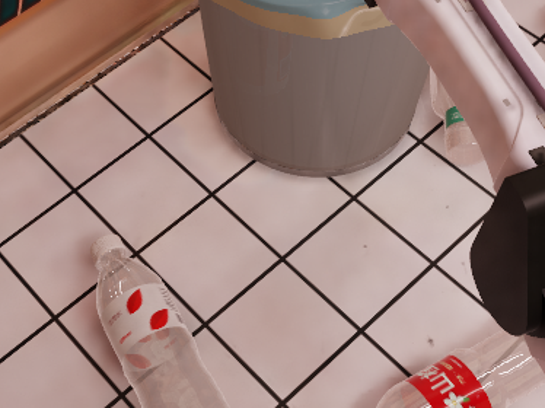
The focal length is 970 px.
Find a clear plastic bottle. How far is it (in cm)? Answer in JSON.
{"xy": [155, 354], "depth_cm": 81.0}
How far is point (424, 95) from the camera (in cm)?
103.5
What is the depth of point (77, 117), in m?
1.055
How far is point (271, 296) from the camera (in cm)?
90.6
